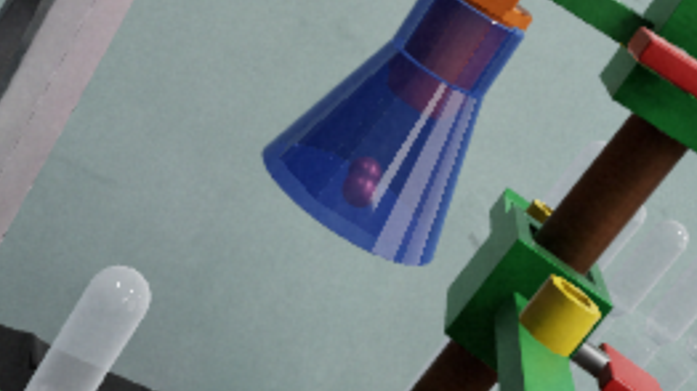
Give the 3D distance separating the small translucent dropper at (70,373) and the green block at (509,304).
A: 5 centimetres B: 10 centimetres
B: 10 centimetres
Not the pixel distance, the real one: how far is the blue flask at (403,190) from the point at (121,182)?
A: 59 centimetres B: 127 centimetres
A: 59 centimetres
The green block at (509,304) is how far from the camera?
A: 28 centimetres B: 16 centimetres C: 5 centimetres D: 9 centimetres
A: 28 centimetres
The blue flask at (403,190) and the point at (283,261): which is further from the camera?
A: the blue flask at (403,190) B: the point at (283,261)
B: the point at (283,261)
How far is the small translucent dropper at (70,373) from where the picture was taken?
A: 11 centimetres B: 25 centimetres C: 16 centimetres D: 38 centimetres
B: 25 centimetres
